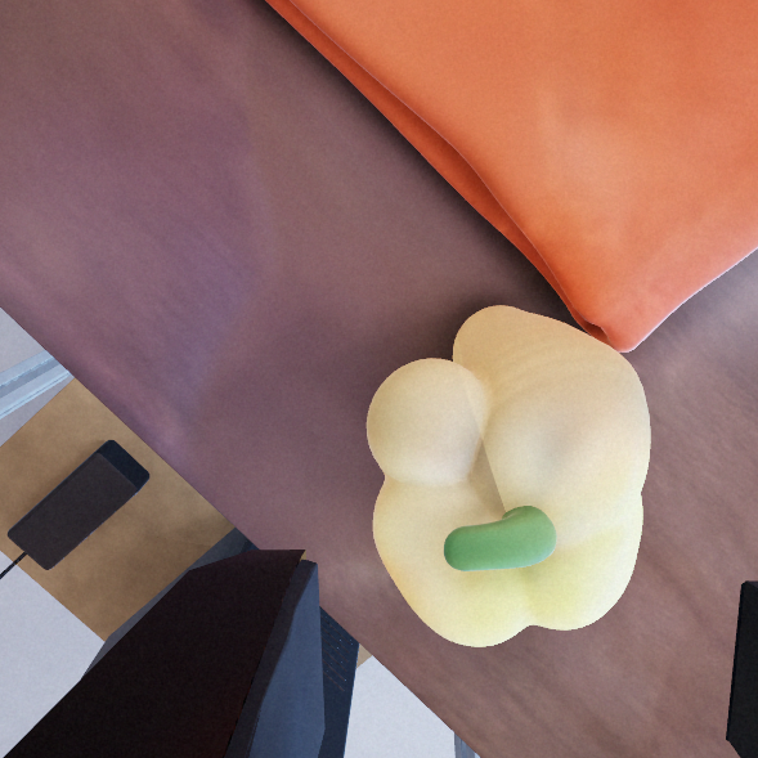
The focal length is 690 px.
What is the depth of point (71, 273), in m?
0.150
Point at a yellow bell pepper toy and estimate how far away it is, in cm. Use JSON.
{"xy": [519, 422], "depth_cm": 10.4}
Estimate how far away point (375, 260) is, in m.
0.151
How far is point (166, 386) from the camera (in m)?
0.155
